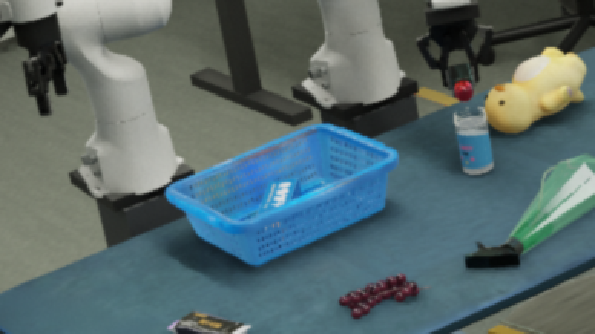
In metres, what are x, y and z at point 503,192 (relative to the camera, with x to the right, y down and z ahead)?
(0.351, 0.043, 3.443)

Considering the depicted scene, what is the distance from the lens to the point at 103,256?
11.492 feet

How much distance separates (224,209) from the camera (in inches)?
138.49

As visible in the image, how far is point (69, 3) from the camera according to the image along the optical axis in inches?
140.63

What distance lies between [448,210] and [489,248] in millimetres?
229

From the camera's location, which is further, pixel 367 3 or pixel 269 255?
pixel 367 3

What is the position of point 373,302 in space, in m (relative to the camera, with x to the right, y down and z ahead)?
(0.118, 0.211, 3.135)

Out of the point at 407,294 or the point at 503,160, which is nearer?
the point at 407,294

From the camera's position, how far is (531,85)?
3.650 metres

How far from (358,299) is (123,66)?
2.484 ft

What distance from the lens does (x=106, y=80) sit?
142.33 inches

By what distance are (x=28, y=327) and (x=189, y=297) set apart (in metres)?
0.271

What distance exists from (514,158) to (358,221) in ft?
1.060

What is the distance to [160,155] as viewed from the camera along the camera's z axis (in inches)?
145.72

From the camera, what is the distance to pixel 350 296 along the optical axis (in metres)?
3.130

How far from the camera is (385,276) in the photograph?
127.25 inches

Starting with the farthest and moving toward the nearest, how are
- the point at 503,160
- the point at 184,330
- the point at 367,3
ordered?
the point at 367,3 > the point at 503,160 > the point at 184,330
